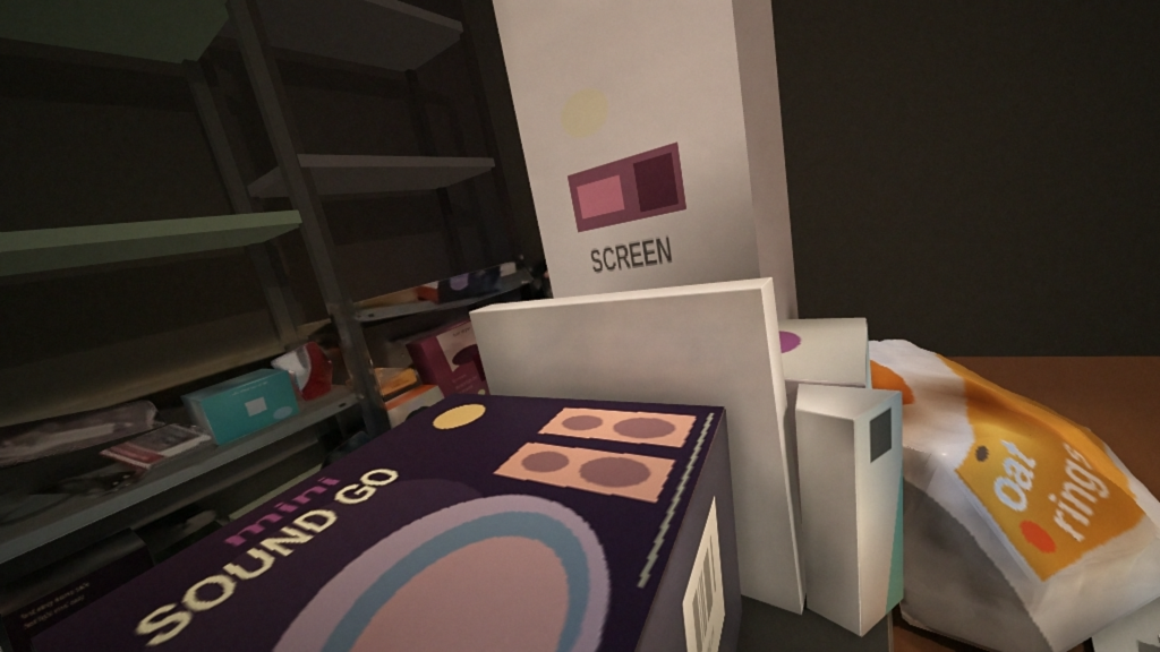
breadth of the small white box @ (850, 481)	3.4 cm.
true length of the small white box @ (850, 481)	8.5 cm.
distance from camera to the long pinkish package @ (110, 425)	87.4 cm.
